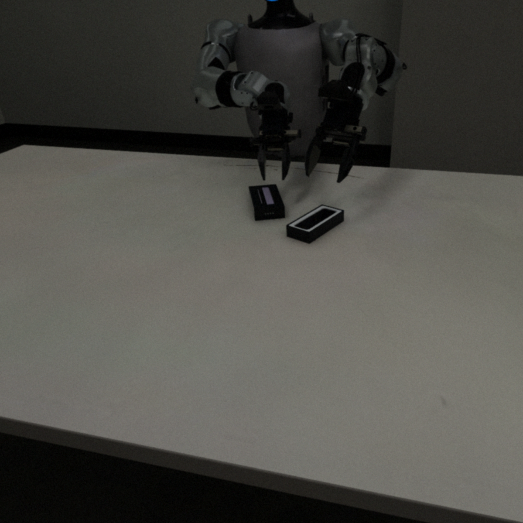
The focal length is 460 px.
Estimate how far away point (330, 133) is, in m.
0.765
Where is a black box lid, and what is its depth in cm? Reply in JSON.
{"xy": [262, 203], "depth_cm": 82.1}
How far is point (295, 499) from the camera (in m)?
1.206
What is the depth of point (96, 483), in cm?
125.3
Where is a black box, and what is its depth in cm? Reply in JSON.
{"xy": [325, 227], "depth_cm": 76.5}
